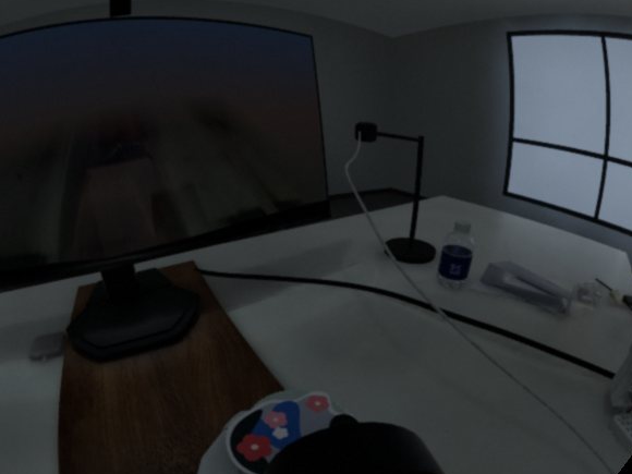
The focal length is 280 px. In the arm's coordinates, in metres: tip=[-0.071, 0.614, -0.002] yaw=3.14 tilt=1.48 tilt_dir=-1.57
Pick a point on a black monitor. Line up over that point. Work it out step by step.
Black monitor: pixel (47, 179)
Where the gripper would land: (291, 423)
Gap right in the picture ≈ -0.292 m
Gap up in the picture ≈ 0.187 m
Picture right, in the arm's axes = (cos(yaw), sin(yaw)) = (cos(3.14), sin(3.14)) = (-1.000, 0.002)
Picture up, in the arm's axes = (-sin(yaw), cos(yaw)) = (-0.002, -1.000)
Move = gap right · picture right + gap up · picture up = -0.292 · (-1.000, 0.002) + 0.187 · (-0.002, -1.000) = (0.292, -0.188) m
Goal = tip + move = (-0.071, 0.614) + (0.292, -0.188) = (0.221, 0.426) m
Distance to move = √(0.292² + (-0.188)²) = 0.347 m
Lined up to begin with (within 0.02 m)? 0.347 ≥ 0.02, so no
